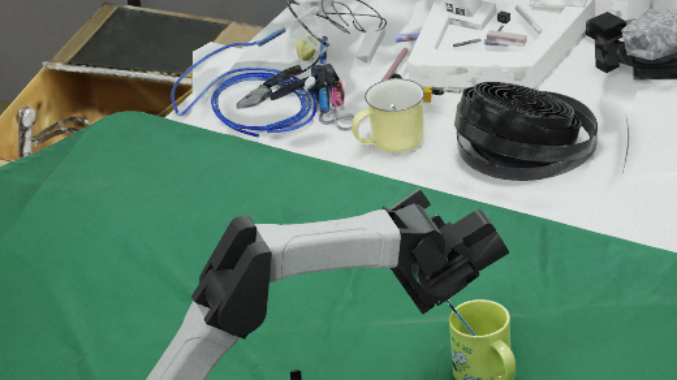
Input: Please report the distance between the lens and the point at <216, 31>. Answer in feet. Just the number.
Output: 17.2
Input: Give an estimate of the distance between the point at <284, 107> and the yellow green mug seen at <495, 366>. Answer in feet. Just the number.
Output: 2.9
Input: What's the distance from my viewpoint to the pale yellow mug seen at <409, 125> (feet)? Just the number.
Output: 14.8
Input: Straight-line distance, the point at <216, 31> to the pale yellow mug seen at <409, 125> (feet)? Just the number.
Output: 2.8
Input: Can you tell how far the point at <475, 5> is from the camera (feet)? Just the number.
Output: 15.6
